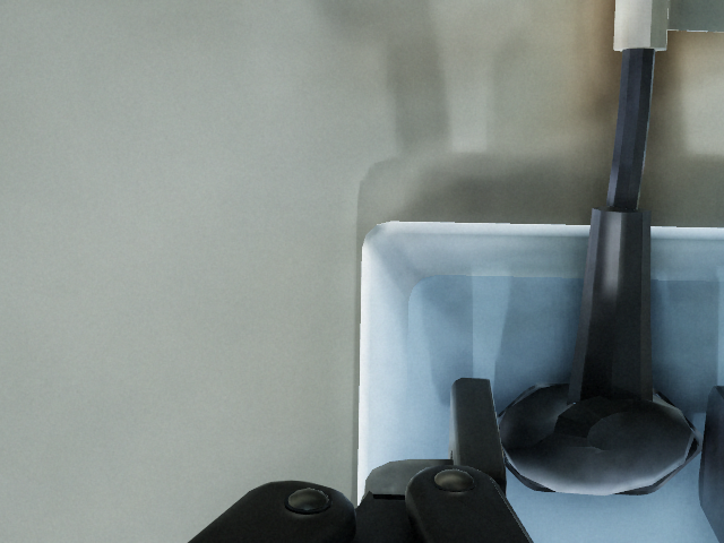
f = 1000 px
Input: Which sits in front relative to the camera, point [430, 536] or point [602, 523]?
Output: point [430, 536]
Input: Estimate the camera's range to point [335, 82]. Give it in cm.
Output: Depth: 19.0 centimetres.
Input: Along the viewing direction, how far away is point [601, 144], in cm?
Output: 18.7 centimetres.
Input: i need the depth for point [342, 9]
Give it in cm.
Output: Somewhere near 18.9 centimetres.
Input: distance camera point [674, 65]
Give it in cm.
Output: Somewhere near 18.5 centimetres.
